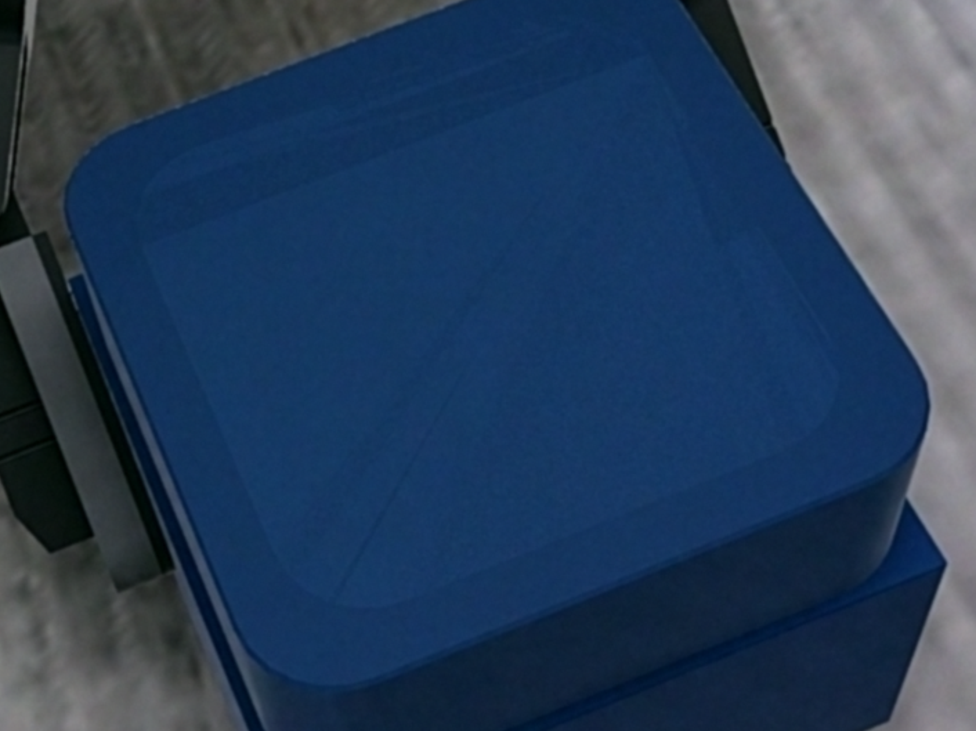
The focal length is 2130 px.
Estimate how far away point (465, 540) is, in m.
0.171
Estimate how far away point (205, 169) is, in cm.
19.3
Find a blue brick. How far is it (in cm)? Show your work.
Position in the image: (637, 419)
Endpoints: (174, 561), (865, 280)
Size in pixels = √((865 - 174)² + (561 - 280)²) = 746 px
Real size ≈ 6.4 cm
Depth = focal length · real size / size in pixels = 2130 · 6.4 / 746 = 18.3 cm
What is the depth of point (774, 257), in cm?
18.1
